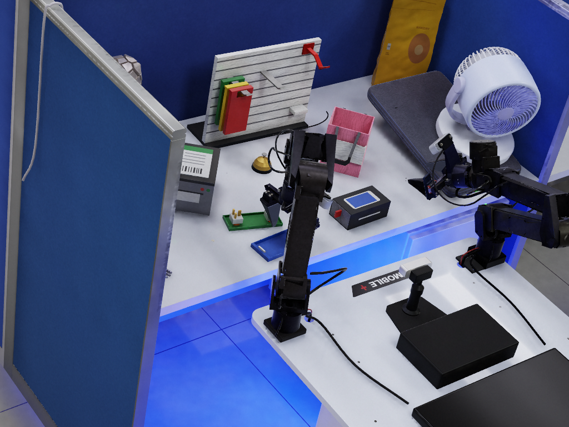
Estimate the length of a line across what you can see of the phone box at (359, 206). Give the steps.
Actual size ≈ 8.7 cm
Edges: (354, 191), (365, 224)
Size in pixels = √((365 − 354)² + (224 − 191)²) = 35 px
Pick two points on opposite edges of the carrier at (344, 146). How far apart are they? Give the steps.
Actual size ≈ 16.2 cm
Edges: (338, 172), (354, 111)
Size in pixels = √((354 − 338)² + (172 − 111)²) = 63 px
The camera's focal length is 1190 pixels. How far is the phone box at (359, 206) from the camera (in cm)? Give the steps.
Distance from the camera = focal length × actual size / size in pixels = 1190 × 8.7 / 35 = 295.8 cm
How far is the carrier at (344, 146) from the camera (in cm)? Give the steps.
Distance from the camera = focal length × actual size / size in pixels = 1190 × 16.2 / 63 = 306.0 cm
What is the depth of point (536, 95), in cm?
300.2
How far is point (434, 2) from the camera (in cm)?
327.3
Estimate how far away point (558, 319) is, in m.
2.732
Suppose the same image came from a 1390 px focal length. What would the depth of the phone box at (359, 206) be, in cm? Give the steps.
Distance from the camera = focal length × actual size / size in pixels = 1390 × 8.7 / 35 = 345.5 cm
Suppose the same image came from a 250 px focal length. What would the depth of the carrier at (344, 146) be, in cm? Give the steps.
Distance from the camera = focal length × actual size / size in pixels = 250 × 16.2 / 63 = 64.3 cm
